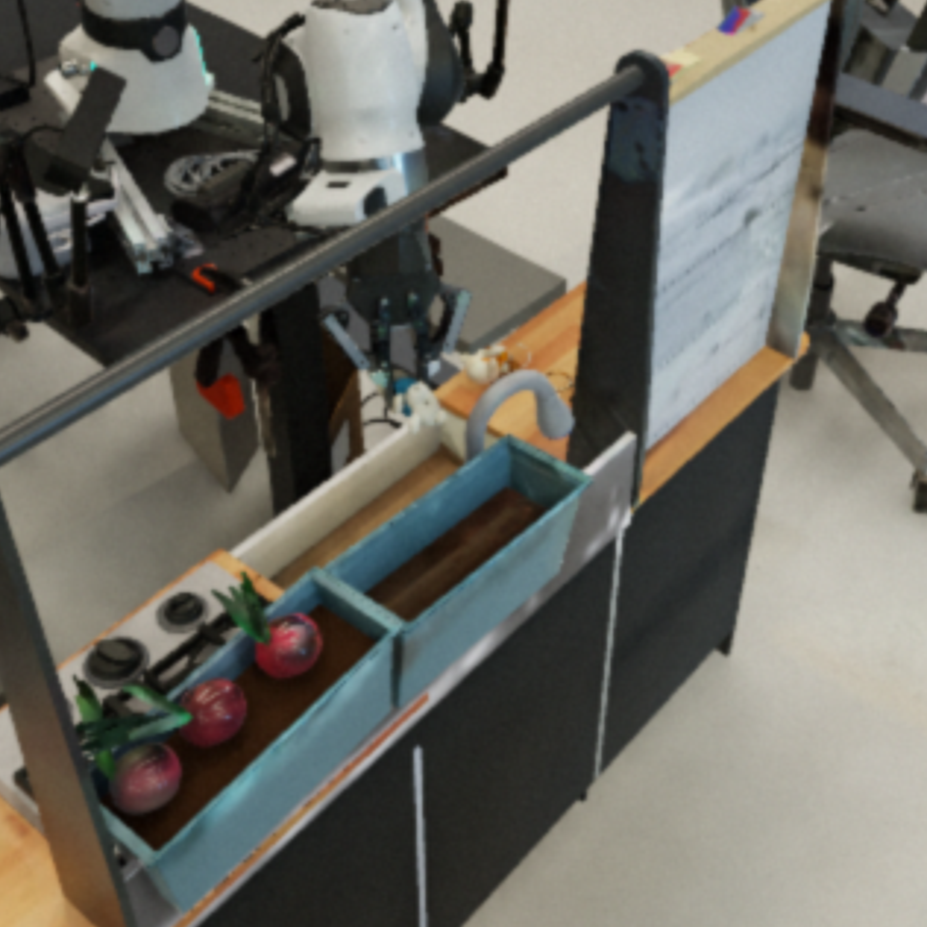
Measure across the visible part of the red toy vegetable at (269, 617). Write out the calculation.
Physical size: about 9.3 cm
Edge pixels: (240, 574), (305, 671)
Size in the image = sqrt((305 - 240)^2 + (671 - 574)^2) = 117 px
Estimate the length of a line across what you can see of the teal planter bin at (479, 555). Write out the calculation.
Physical size: about 22.8 cm
Edge pixels: (390, 615), (586, 474)
Size in the image = sqrt((586 - 390)^2 + (615 - 474)^2) = 241 px
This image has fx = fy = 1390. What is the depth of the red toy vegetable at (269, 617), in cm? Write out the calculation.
Distance from the camera = focal length * physical size / size in the image = 1390 * 9.3 / 117 = 110.5 cm
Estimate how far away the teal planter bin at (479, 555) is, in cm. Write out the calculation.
Distance from the camera = focal length * physical size / size in the image = 1390 * 22.8 / 241 = 131.5 cm
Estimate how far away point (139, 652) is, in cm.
131.2
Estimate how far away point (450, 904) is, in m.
1.62
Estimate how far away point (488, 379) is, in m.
1.65
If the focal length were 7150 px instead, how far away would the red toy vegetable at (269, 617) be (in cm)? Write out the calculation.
Distance from the camera = focal length * physical size / size in the image = 7150 * 9.3 / 117 = 568.3 cm
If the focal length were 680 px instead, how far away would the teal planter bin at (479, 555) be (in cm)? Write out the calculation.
Distance from the camera = focal length * physical size / size in the image = 680 * 22.8 / 241 = 64.3 cm
